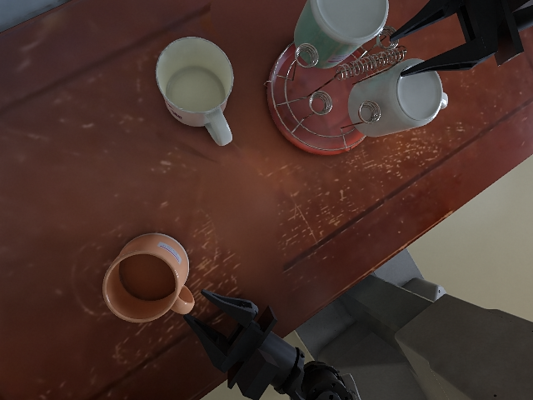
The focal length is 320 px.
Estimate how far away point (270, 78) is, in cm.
48.5
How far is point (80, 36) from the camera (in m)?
0.442
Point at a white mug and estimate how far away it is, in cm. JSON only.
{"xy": [189, 62], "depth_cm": 44.9}
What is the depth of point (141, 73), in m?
0.459
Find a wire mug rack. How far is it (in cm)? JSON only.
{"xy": [321, 125], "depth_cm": 51.3}
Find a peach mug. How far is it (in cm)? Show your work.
Pixel: (156, 276)
Edge pixels: (102, 286), (189, 269)
Apparent size = √((189 - 102)² + (286 - 269)²) = 89 px
Actual size ≈ 11.6 cm
Distance from the camera = focal length · actual size / apparent size = 320 · 11.6 / 89 = 41.7 cm
